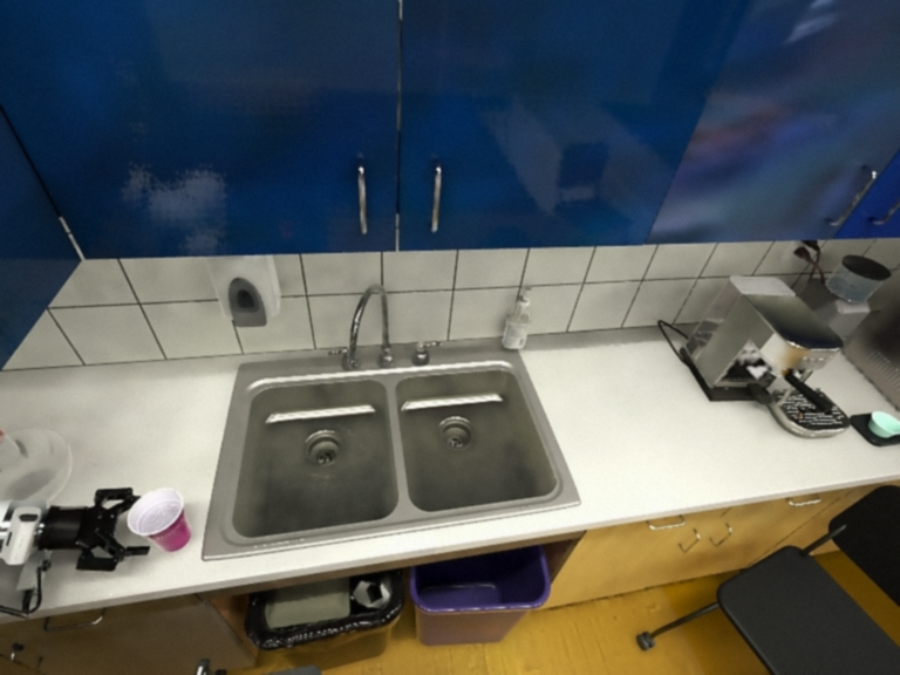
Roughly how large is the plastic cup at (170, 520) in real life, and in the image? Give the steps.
Actual span ≈ 12.5 cm
Edges: (137, 500), (190, 533)
Apparent span = √((190 − 137)² + (533 − 500)²) = 62 px
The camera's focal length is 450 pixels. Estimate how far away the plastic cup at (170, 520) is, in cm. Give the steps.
Depth = focal length × actual span ÷ apparent span = 450 × 12.5 ÷ 62 = 90.7 cm
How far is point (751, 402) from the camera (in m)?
1.352
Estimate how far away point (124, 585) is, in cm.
85.7
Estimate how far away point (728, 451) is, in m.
1.211
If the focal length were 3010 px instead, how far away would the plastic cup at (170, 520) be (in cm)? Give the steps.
Depth = focal length × actual span ÷ apparent span = 3010 × 12.5 ÷ 62 = 606.9 cm
